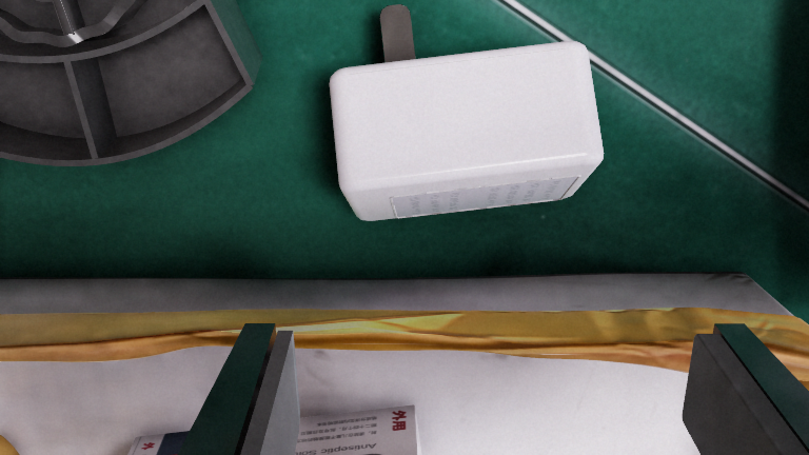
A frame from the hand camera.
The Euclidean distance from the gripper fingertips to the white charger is 0.051 meters.
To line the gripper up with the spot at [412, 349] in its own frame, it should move 0.011 meters to the left and 0.018 meters down.
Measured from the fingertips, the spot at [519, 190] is 0.060 meters away.
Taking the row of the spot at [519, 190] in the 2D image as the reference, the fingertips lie below it.
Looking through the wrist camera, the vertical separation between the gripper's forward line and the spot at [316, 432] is 0.066 meters down.
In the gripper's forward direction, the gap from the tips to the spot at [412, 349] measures 0.037 meters.
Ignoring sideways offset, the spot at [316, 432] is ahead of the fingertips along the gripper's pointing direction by 0.076 meters.
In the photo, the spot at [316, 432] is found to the left of the gripper.
